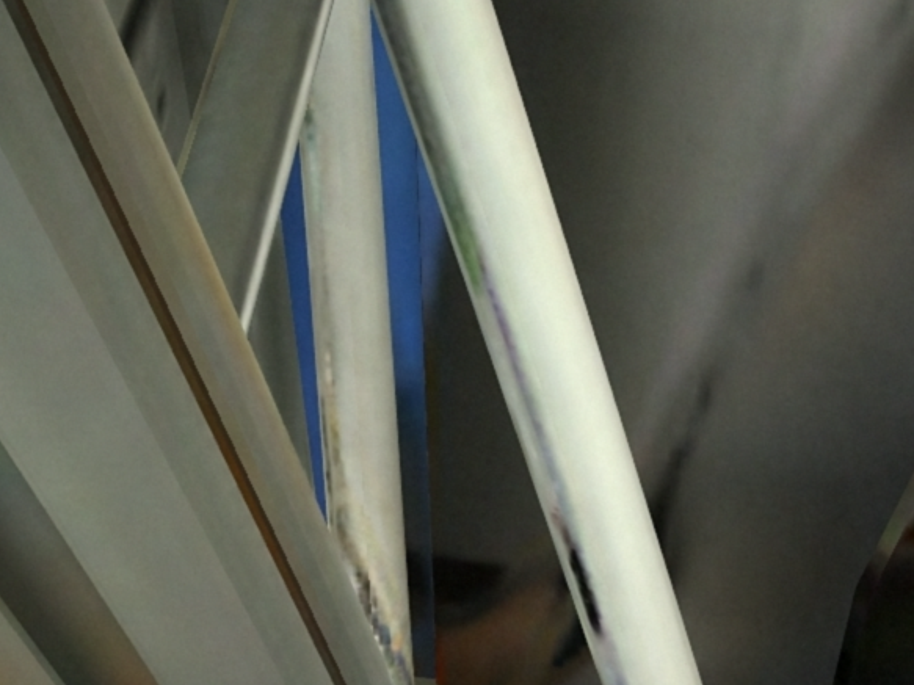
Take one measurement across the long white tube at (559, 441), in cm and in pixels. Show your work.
True size ≈ 3.2 cm
Opposite edges: (523, 454), (620, 422)
Apparent size = √((620 − 523)² + (454 − 422)²) = 102 px
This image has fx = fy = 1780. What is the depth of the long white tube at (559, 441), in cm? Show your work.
Distance from the camera = focal length × true size ÷ apparent size = 1780 × 3.2 ÷ 102 = 55.8 cm
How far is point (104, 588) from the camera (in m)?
0.174
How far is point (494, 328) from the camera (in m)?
0.538
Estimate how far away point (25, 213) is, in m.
0.133
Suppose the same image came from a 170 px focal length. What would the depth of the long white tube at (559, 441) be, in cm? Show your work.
Distance from the camera = focal length × true size ÷ apparent size = 170 × 3.2 ÷ 102 = 5.3 cm
